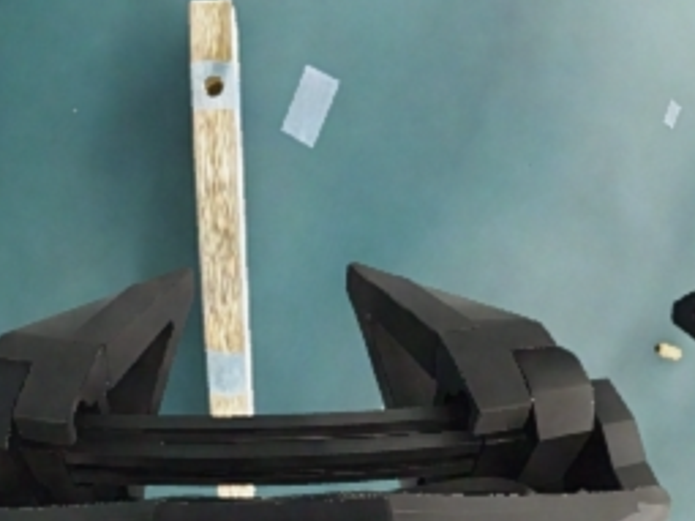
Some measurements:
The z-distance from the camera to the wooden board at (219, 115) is 17.2 centimeters.
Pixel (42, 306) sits 22.1 centimeters from the camera.
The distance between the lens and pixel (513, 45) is 24.1 centimeters.
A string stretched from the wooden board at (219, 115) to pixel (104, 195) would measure 8.6 centimeters.
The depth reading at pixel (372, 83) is 23.2 centimeters.
